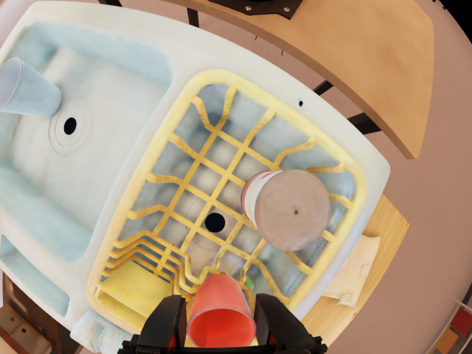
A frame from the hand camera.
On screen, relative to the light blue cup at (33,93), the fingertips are lower.
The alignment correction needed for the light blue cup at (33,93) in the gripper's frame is 16 centimeters left and 16 centimeters up.
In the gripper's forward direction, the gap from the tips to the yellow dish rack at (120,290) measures 1 centimeter.
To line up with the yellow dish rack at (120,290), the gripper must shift left.
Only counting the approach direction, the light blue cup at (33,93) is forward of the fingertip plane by 2 centimeters.
